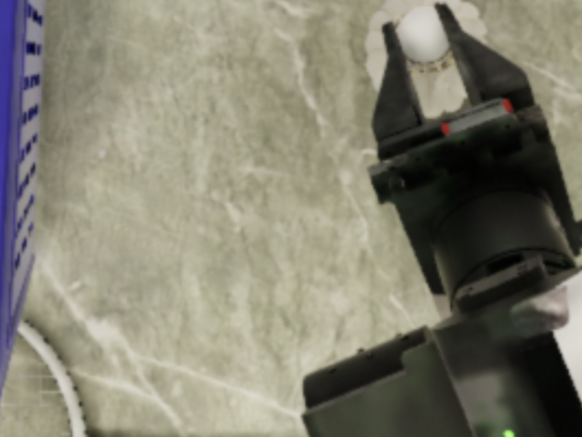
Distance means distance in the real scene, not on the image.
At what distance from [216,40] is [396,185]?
0.730 ft

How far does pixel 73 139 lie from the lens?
2.522 feet

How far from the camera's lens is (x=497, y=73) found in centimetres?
58.7

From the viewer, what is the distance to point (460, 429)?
506 millimetres

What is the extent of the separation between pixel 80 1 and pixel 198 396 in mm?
239

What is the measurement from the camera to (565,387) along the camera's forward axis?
16.72 inches

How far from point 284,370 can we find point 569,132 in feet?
0.686

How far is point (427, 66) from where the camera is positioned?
0.659m

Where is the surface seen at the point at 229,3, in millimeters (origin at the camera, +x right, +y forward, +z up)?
(-35, 759, 123)

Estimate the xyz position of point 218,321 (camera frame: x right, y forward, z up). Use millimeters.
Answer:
(-42, 761, -59)

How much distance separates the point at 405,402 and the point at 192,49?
320 millimetres

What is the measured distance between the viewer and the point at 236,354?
2.492 feet

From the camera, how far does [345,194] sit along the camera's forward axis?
75.3 centimetres

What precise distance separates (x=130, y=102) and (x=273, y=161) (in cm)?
9.0

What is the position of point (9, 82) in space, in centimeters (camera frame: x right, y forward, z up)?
(-11.5, 54.2, 5.6)

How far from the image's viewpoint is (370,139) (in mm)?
751

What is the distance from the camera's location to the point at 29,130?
70.0cm

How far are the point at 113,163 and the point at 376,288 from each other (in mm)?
169
